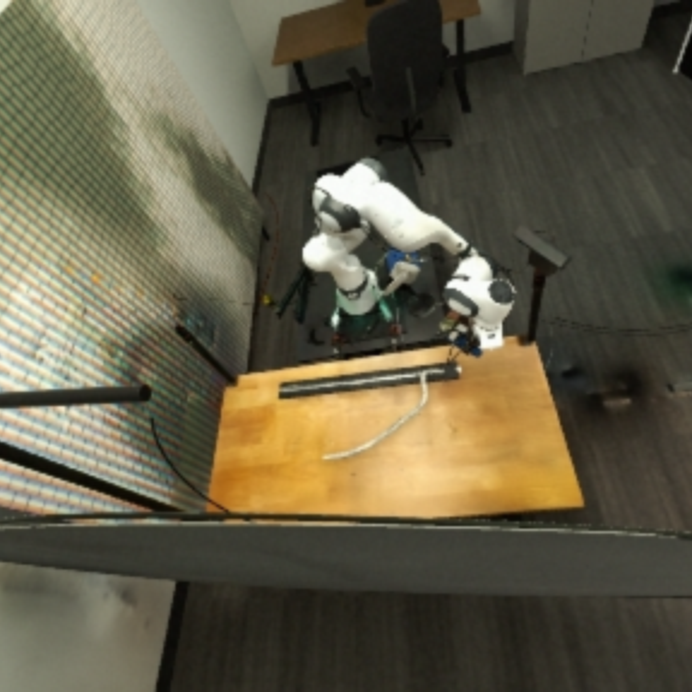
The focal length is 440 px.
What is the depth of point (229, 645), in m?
1.913
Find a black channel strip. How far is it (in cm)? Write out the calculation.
Location: (301, 390)
Edge pixels: (279, 391), (461, 369)
Size in pixels = √((461 - 279)² + (391 - 369)²) = 183 px
Real size ≈ 68.5 cm
Distance = focal length · real size / size in pixels = 440 · 68.5 / 183 = 164.7 cm
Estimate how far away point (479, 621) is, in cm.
176.3
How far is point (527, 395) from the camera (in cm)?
145.3
